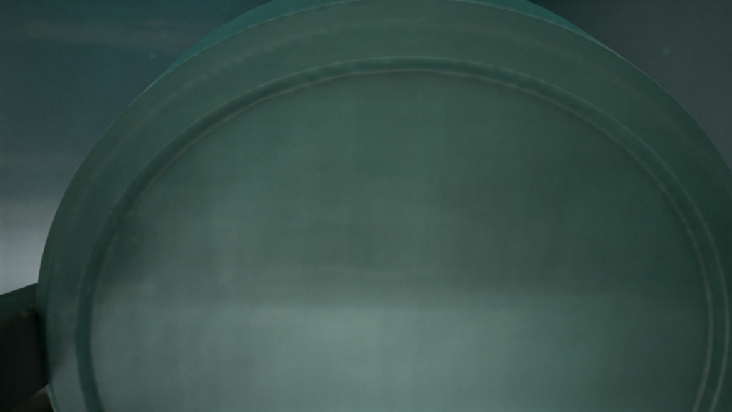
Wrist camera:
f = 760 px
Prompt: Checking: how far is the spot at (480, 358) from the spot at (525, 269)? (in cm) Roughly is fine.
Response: about 1 centimeter

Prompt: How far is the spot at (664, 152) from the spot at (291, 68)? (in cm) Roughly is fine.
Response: about 3 centimeters

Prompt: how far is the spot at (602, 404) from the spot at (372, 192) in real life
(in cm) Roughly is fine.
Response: about 3 centimeters

